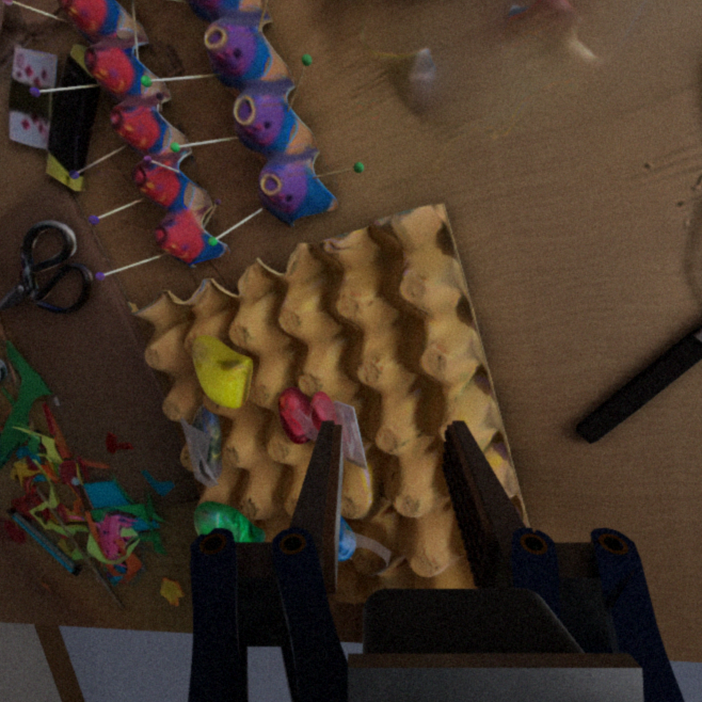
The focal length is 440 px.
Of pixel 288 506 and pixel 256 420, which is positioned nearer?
pixel 288 506

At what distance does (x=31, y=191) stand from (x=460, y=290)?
44.5 centimetres

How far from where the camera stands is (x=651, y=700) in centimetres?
7.3

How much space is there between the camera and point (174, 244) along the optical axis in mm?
346

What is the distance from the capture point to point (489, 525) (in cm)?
11.5

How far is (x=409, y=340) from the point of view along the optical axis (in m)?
0.316

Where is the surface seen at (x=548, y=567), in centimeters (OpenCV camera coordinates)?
(4.3, 4.7, 9.7)

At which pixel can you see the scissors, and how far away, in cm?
(10, 299), 48.4 cm

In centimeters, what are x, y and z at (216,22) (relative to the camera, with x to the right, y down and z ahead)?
(-8.9, -21.7, 27.9)

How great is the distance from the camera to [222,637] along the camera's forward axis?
3.31 inches

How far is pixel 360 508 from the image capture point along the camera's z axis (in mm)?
343

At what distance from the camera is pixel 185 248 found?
1.159 feet

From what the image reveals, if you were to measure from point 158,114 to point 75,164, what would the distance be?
0.126 meters

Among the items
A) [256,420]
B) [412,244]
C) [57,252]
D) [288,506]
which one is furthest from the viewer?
[57,252]

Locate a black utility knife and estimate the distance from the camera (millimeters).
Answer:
[594,431], 292 millimeters

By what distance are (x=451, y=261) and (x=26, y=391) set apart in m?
0.531

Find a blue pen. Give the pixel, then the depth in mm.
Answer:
(77, 569), 597 mm

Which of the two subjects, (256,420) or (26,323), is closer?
(256,420)

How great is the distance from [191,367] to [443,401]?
23.6 centimetres

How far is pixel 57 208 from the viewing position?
0.438m
